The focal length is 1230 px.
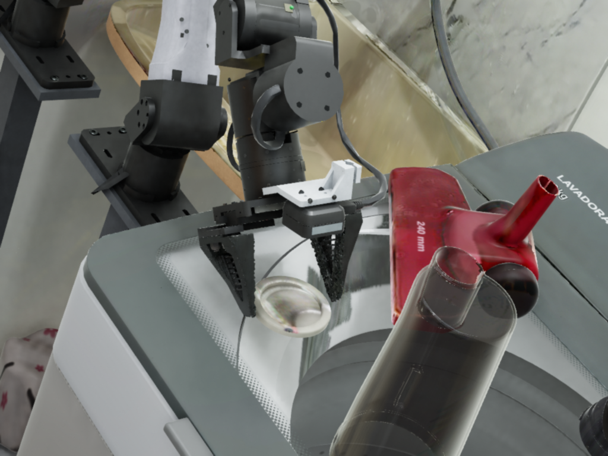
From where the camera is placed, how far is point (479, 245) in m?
1.178

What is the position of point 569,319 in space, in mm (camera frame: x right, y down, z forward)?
(262, 90, 1221)

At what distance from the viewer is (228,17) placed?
1084 mm

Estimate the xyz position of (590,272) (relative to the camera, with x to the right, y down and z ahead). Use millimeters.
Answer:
(298, 47, 1281)

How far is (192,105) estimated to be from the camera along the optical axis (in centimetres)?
124.2

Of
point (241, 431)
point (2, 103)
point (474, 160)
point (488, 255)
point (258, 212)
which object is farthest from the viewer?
point (2, 103)

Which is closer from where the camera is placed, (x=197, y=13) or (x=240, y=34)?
(x=240, y=34)

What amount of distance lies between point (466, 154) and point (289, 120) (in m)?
0.731

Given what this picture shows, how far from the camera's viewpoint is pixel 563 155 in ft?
4.604

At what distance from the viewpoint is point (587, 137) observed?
142.5 cm

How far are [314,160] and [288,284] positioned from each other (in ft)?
2.613

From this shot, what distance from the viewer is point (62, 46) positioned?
1.495 m

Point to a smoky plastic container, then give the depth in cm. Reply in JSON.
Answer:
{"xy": [465, 310], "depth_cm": 87.3}

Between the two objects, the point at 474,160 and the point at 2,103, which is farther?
the point at 2,103

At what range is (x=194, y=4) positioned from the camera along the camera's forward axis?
4.060 ft

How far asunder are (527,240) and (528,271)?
44 mm

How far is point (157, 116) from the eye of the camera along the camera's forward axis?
123.3 cm

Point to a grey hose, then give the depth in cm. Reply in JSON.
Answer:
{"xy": [463, 97], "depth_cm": 167.0}

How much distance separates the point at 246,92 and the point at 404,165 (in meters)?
0.758
